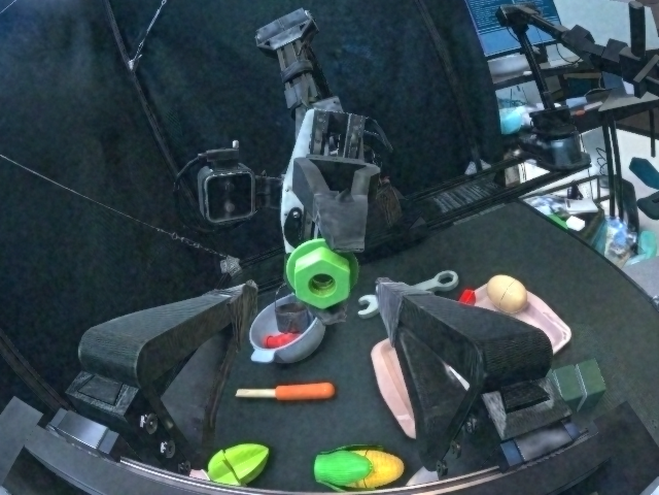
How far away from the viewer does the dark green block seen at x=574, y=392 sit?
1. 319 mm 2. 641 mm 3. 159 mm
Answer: 3.
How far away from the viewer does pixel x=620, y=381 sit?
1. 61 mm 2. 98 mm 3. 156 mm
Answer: 3.
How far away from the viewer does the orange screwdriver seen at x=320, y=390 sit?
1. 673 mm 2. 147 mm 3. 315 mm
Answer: 3.
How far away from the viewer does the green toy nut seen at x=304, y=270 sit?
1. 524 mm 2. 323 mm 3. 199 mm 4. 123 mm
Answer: 4.
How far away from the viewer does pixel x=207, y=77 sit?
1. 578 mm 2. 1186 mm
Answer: 1.
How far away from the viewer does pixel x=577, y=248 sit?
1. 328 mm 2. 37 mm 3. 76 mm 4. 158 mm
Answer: 1.
